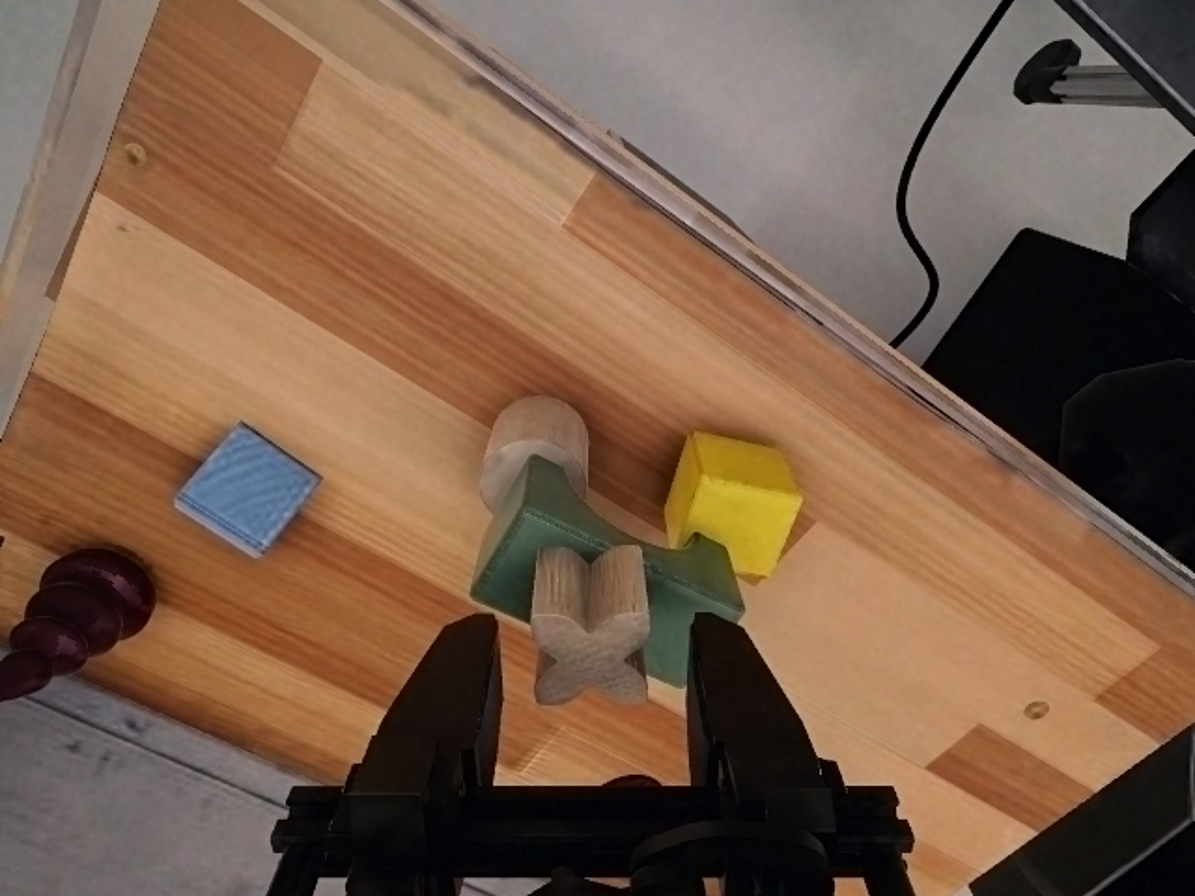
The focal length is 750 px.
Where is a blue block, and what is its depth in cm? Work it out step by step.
Pixel: (247, 475)
Edge pixels: (214, 531), (280, 448)
Size in the image = √((280 - 214)² + (531 - 448)²) = 106 px
True size ≈ 3.1 cm
Depth = focal length × true size / size in the image = 750 × 3.1 / 106 = 21.9 cm
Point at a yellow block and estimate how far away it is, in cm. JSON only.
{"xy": [753, 493], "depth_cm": 20.0}
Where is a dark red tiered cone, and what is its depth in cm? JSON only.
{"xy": [107, 596], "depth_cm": 23.1}
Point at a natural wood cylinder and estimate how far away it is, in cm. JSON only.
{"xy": [521, 430], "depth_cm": 19.7}
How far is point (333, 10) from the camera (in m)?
0.18
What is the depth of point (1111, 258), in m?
0.60
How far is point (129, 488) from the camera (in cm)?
23.3
